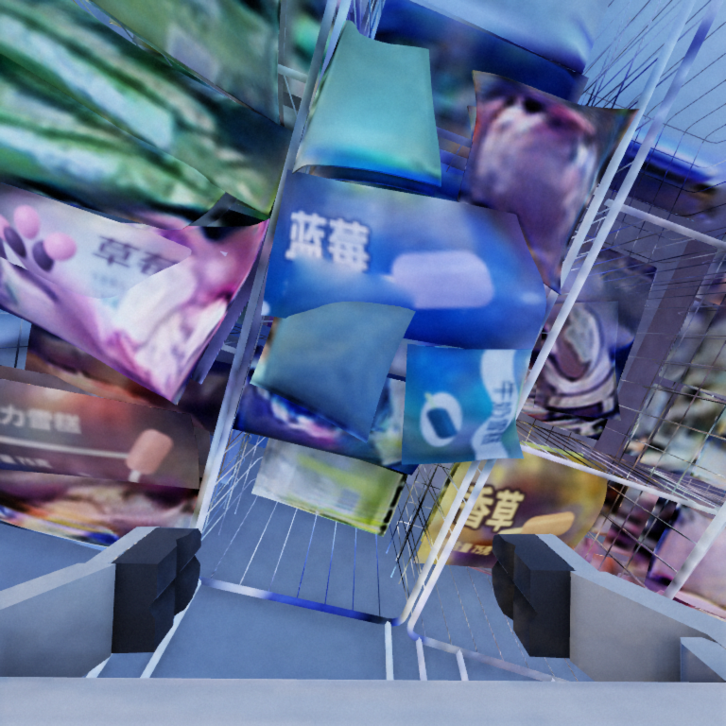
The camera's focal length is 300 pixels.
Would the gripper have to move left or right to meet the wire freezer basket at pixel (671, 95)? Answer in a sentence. The lateral correction needed for the wire freezer basket at pixel (671, 95) is to the right.
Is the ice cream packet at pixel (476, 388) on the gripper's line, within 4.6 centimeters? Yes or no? No
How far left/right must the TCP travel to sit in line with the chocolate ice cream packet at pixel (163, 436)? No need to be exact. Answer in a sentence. Compared with the fingertips, the chocolate ice cream packet at pixel (163, 436) sits off to the side by 14 centimeters to the left.
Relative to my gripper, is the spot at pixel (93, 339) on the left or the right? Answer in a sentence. Aligning the TCP with the spot at pixel (93, 339) requires a shift to the left.
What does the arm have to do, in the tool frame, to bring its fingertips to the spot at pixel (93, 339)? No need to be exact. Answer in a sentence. In the end effector's own frame, reaching the spot at pixel (93, 339) takes a move of 15 centimeters to the left, 7 centimeters up and 10 centimeters forward.
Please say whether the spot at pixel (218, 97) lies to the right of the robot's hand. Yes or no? No
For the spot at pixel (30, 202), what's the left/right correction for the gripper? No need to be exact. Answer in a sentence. The arm's lateral step to align the jaws with the spot at pixel (30, 202) is 19 centimeters to the left.
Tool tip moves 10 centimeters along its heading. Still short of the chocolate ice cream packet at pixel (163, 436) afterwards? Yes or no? Yes
